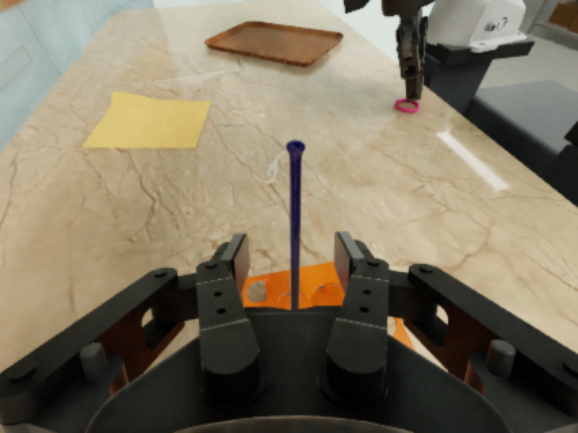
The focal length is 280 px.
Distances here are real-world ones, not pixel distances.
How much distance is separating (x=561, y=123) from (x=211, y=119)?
722 mm

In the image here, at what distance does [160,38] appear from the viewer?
729 mm

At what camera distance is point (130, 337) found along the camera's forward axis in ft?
0.279

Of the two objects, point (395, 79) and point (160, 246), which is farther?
point (395, 79)

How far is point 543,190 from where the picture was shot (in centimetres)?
33.6

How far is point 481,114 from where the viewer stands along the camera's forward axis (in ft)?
2.226

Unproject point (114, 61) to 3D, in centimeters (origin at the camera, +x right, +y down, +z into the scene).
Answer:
(-39.8, -35.2, 62.4)

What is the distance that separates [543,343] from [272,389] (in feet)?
0.220

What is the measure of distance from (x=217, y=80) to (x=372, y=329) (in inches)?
23.35

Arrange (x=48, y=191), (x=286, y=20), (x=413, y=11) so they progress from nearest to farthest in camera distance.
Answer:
(x=48, y=191) → (x=413, y=11) → (x=286, y=20)

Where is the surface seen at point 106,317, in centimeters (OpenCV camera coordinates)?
(-5.5, 3.0, 8.2)

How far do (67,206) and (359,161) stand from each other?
365 mm

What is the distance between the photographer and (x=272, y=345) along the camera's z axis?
0.071m

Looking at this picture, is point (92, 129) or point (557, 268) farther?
point (92, 129)

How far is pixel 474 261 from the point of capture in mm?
270

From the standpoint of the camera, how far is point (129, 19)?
0.855 metres

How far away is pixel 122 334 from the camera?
3.22 inches
